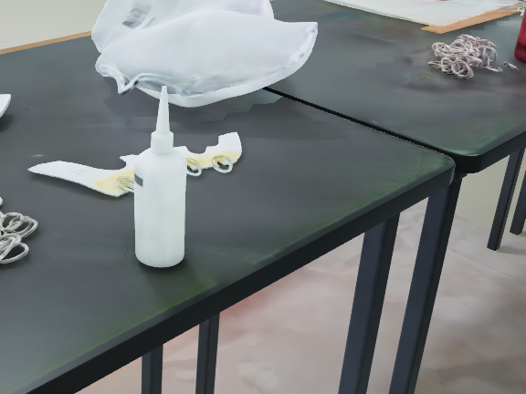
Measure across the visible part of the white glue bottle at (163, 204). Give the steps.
Actual span ~ 3.9 cm
Endpoints: (134, 204), (185, 204)
Span in the image = 185 - 134 = 51 px
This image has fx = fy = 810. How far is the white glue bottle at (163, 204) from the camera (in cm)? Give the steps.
Distance = focal length * actual span / span in the image = 810 * 3.9 / 51 = 61.9 cm
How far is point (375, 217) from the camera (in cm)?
73.9
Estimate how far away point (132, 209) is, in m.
0.717
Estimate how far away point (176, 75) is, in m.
0.890
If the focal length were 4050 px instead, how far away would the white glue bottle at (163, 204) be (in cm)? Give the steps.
Distance = focal length * actual span / span in the image = 4050 * 3.9 / 51 = 309.7 cm
